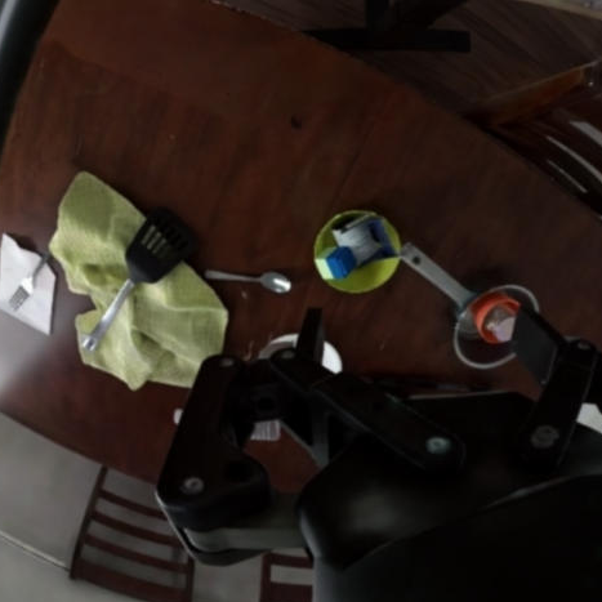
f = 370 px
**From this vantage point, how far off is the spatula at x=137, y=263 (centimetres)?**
50.5

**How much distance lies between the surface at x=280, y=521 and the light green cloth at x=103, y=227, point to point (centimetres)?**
53.6

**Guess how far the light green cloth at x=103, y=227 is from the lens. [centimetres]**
49.7

